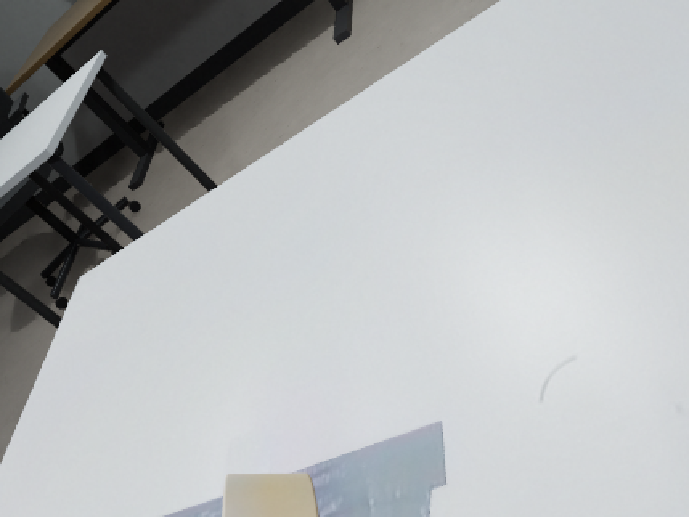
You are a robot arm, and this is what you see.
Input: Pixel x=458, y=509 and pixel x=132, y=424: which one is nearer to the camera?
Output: pixel x=458, y=509
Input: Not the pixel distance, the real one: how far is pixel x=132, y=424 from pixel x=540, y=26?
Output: 54.4 centimeters
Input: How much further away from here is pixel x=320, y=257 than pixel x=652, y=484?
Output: 33.5 centimeters
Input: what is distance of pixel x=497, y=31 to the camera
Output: 79.5 centimeters
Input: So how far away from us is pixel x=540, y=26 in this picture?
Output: 74.8 centimeters
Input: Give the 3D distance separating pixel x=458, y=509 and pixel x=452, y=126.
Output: 39.9 centimeters
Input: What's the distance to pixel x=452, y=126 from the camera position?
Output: 72.5 centimeters
